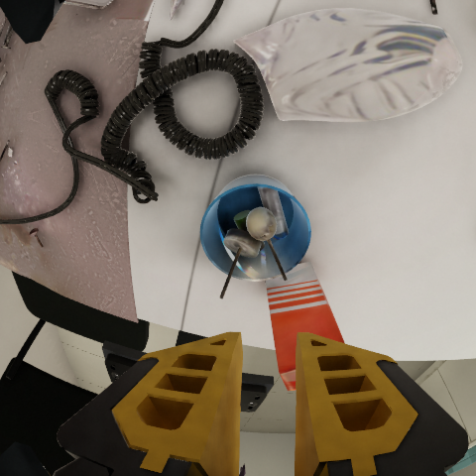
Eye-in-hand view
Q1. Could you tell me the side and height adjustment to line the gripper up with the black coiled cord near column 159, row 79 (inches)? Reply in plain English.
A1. Approximately 2.3 in left and 4.1 in up.

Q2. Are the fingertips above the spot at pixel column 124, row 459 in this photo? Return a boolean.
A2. True.

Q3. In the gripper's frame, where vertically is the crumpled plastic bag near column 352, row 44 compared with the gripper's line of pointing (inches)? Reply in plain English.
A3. Nudge it 4.8 in up.

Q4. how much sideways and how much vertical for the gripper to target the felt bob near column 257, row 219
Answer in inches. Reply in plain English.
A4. 0.3 in left and 0.9 in up.

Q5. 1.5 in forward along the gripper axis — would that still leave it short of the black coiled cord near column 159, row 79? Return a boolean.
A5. true

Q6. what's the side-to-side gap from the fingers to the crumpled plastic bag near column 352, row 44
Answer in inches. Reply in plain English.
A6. It's 1.6 in right.

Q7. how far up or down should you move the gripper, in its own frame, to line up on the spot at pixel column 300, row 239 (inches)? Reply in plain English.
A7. Estimate: 0.4 in up.

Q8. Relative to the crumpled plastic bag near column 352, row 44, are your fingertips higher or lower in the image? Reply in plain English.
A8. In the image, the fingertips appear lower than the crumpled plastic bag near column 352, row 44.

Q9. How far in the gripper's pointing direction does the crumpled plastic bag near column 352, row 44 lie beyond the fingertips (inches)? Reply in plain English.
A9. 2.5 in.

